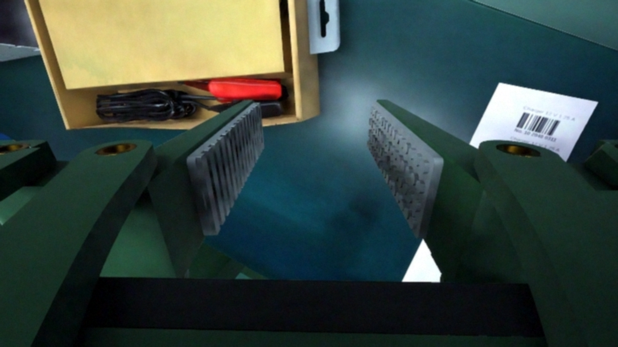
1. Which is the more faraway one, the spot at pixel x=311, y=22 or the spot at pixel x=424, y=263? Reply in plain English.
The spot at pixel x=424, y=263 sits farther back.
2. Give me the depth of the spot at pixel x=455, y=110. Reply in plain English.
That's 227mm.
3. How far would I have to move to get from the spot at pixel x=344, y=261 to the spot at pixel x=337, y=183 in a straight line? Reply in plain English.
97mm
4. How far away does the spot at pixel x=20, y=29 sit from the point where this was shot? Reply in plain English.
The depth is 329mm.
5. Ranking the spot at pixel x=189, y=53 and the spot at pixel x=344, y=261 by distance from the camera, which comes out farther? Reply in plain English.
Probably the spot at pixel x=344, y=261.
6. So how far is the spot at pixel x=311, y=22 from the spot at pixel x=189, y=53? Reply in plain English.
~105mm
